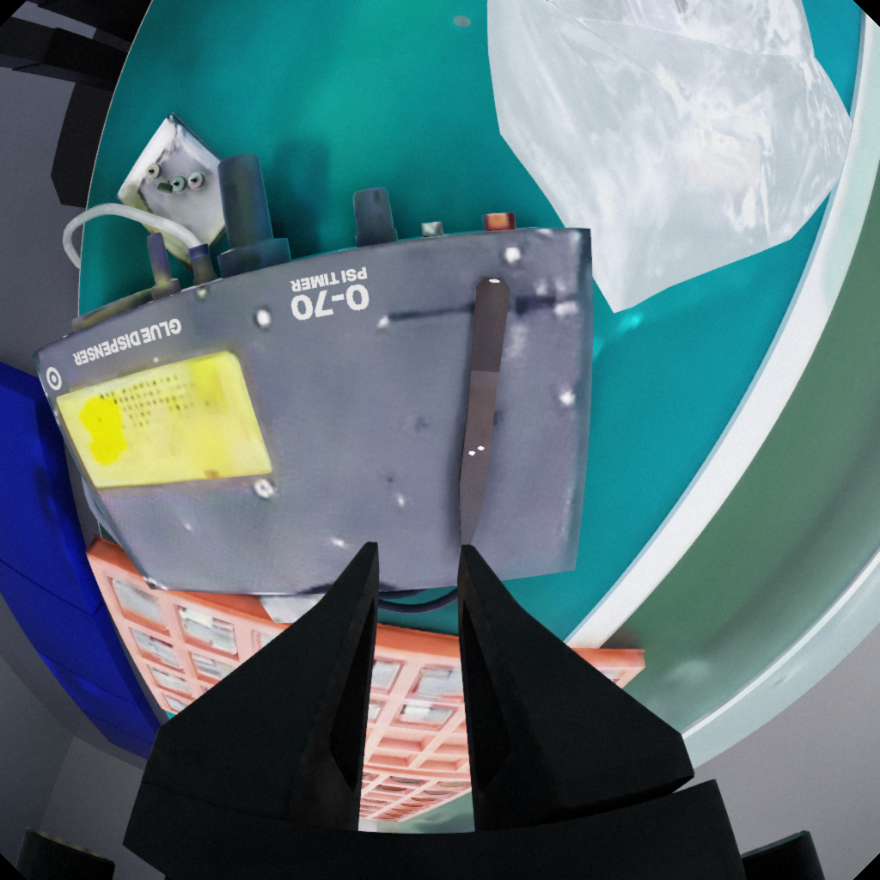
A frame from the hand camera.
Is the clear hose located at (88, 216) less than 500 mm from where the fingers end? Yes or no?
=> Yes
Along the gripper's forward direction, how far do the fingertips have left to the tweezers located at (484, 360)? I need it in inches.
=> About 2 in, forward only.
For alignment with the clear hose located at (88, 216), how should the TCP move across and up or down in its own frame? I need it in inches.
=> It's 7 in to the left and 5 in up in the gripper's frame.
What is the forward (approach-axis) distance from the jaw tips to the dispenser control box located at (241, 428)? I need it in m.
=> 0.05 m ahead.
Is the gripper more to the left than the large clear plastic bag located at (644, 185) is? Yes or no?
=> Yes
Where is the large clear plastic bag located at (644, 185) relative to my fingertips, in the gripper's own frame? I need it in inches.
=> The hand-frame displacement from the fingertips to the large clear plastic bag located at (644, 185) is 3 in to the right, 4 in up and 3 in forward.
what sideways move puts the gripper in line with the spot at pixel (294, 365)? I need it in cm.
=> Probably 4 cm to the left.
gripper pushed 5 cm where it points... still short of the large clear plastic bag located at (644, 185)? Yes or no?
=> Yes
